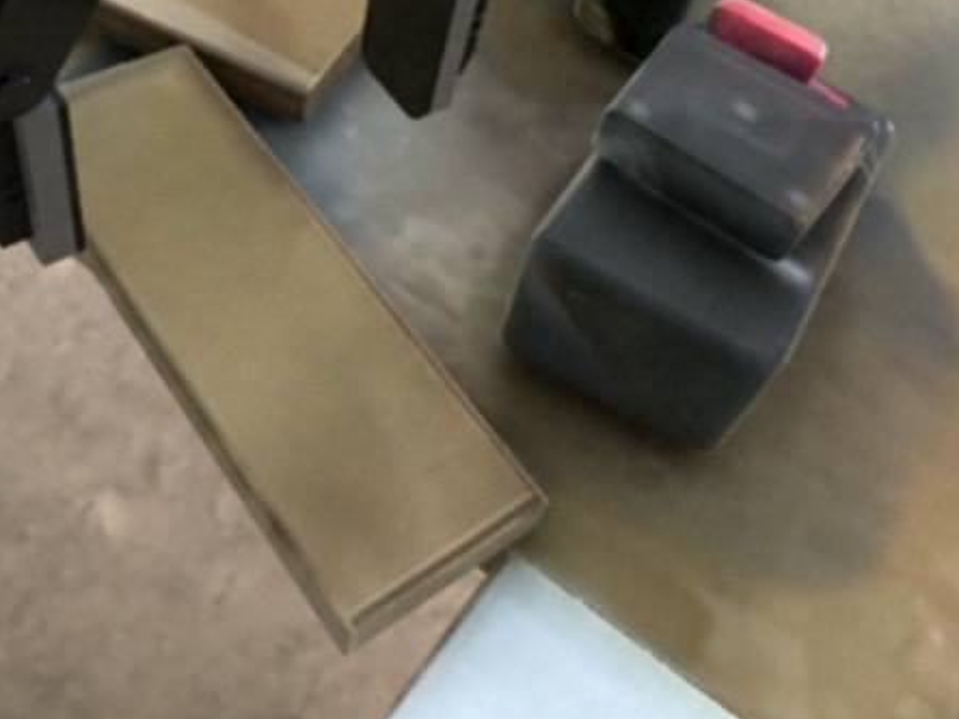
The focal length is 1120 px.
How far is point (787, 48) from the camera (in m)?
0.264
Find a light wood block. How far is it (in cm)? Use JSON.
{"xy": [357, 534], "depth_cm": 20.9}
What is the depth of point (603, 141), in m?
0.243
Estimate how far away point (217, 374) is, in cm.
22.4
